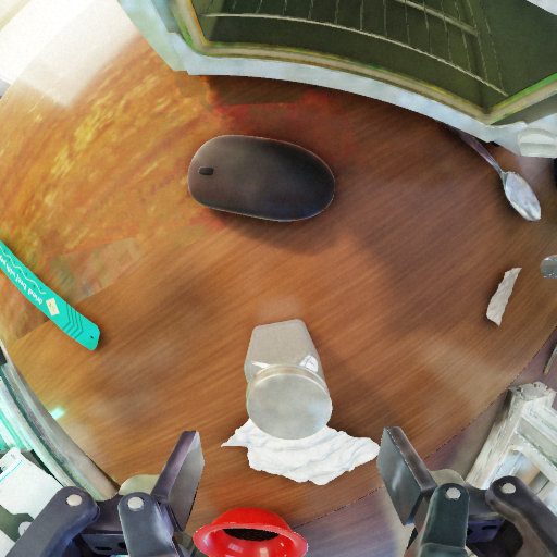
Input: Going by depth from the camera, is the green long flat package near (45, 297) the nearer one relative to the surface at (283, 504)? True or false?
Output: true
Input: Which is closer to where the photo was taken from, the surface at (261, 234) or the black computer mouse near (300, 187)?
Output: the black computer mouse near (300, 187)
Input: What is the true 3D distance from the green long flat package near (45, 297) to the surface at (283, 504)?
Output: approx. 0.372 m
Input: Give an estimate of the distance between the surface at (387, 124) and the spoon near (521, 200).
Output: approx. 0.181 m
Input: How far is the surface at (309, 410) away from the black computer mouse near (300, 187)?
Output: approx. 0.147 m
